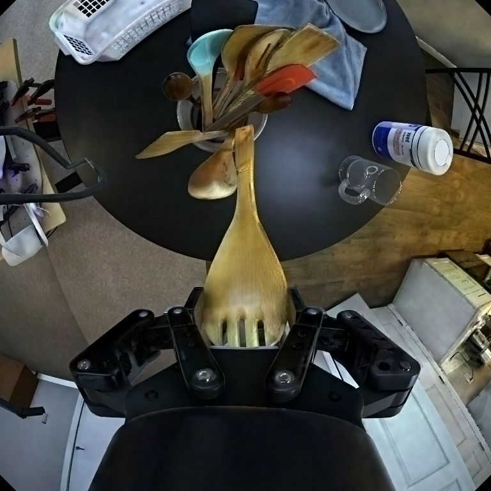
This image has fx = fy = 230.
### State whether the clear mug seen at x=370, y=176 appears left or right of the gripper. Answer in JSON.
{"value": "right"}

### Distance from the jaw tips to the wooden spatula seen at x=309, y=39 along the approach axis? (Unit: millimeters) Answer in JSON.
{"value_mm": 75}

### How far forward until the jaws are level with the clear mug seen at x=370, y=176? (Unit: millimeters) Answer in JSON.
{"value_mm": 302}

